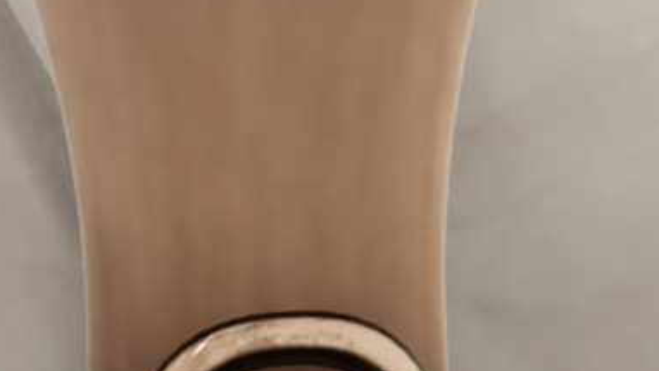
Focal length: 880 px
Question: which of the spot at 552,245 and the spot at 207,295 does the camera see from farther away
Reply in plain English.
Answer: Of the spot at 552,245 and the spot at 207,295, the more remote from the camera is the spot at 552,245.

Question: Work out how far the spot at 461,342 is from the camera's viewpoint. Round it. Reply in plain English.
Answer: The distance between the lens and the spot at 461,342 is 21 centimetres.

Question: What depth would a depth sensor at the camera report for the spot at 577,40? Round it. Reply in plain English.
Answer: The picture puts the spot at 577,40 at a depth of 25 centimetres.

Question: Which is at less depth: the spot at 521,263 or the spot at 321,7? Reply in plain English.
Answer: Of the spot at 521,263 and the spot at 321,7, the one in front from the camera's view is the spot at 321,7.

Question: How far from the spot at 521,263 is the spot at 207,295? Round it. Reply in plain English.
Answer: The vector from the spot at 207,295 to the spot at 521,263 has a length of 15 centimetres.

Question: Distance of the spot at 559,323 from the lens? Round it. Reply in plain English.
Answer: The distance from the camera to the spot at 559,323 is 21 centimetres.

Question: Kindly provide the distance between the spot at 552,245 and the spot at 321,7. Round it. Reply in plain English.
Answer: The spot at 552,245 and the spot at 321,7 are 15 centimetres apart.

